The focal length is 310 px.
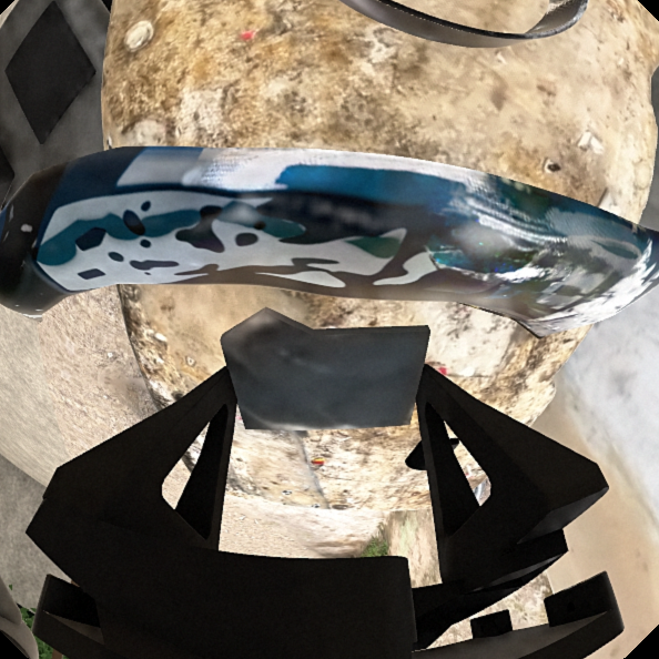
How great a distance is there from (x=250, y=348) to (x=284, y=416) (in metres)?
0.04

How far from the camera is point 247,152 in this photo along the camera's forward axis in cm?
10.6

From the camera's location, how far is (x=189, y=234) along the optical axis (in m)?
0.12

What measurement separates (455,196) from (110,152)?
0.528 feet

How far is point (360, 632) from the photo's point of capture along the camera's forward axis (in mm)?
26

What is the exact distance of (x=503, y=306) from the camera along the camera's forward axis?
17.9 cm

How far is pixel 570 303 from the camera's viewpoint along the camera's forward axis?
150 mm

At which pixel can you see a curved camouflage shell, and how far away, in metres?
(502, 245), 0.115 metres

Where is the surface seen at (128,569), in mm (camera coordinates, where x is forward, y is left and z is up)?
(31, 32, -39)

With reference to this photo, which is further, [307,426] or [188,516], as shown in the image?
[307,426]

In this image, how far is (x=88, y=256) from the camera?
0.421 feet

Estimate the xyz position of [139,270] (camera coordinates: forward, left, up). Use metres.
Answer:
(0.145, 0.104, 0.032)

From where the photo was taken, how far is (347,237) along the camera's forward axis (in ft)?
0.39

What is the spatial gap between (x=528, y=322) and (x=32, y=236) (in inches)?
12.86

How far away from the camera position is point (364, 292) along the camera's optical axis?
169mm

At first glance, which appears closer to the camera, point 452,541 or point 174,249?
point 452,541

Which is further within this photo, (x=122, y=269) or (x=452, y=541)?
(x=122, y=269)

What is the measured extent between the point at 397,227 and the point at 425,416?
7.2 centimetres

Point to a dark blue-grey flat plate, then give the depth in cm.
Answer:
(376, 376), 11.0 cm
